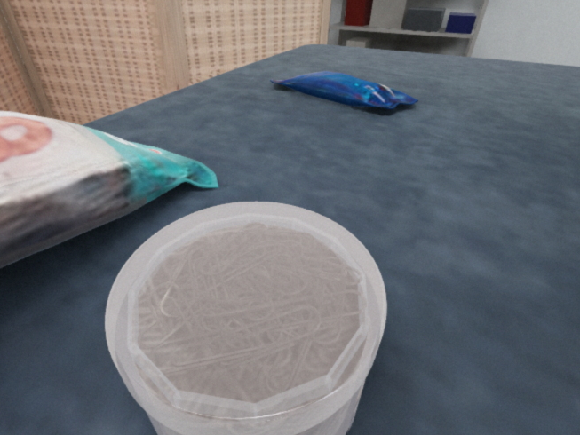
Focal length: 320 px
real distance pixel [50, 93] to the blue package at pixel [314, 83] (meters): 0.957
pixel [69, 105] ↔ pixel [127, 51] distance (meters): 0.292
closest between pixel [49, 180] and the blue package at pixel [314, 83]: pixel [49, 180]
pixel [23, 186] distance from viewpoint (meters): 0.102
